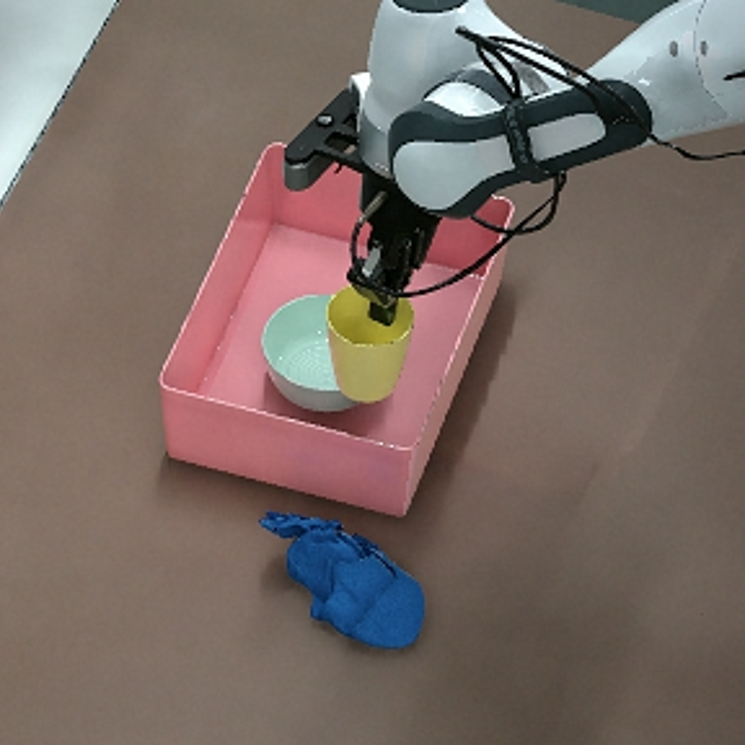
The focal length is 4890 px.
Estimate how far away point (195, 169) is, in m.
4.649
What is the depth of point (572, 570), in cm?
431.5
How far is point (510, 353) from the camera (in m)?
4.488
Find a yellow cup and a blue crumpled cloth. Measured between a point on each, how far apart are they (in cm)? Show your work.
Yellow cup: pixel (358, 353), depth ≈ 419.9 cm
Blue crumpled cloth: pixel (340, 591), depth ≈ 426.2 cm
Gap across the image ≈ 20.8 cm
Depth gap = 426.2 − 419.9 = 6.3 cm
Total distance = √(gap across the image² + depth gap²) = √(20.8² + 6.3²) = 21.7 cm
